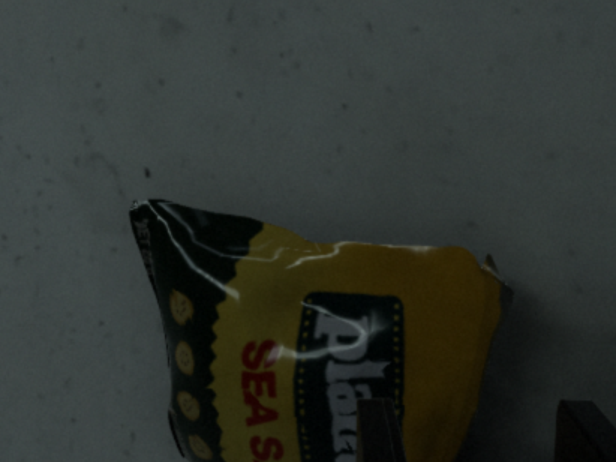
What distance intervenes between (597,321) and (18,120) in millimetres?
228

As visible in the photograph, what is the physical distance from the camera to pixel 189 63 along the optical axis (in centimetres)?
28.0

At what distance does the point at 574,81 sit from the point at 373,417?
0.422 ft

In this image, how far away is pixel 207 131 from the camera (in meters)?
0.282

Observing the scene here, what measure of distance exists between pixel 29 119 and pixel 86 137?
0.092 ft

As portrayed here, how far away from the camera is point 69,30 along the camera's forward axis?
297mm

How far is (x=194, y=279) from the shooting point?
9.30 inches

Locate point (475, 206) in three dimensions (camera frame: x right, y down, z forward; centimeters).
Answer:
(5.3, -0.8, 24.9)

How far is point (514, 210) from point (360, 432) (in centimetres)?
11.9

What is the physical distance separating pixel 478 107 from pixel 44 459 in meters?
0.240

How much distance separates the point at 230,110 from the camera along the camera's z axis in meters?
0.277

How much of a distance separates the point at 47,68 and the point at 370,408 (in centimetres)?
21.0

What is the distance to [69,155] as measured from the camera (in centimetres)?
30.8

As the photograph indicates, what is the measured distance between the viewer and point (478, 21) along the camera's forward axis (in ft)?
0.783

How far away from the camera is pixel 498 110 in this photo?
9.49 inches

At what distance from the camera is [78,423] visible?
33.3 centimetres

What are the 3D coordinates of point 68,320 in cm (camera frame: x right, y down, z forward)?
(-9.9, 3.7, 32.5)

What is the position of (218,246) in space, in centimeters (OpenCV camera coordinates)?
(-2.7, 0.5, 23.8)
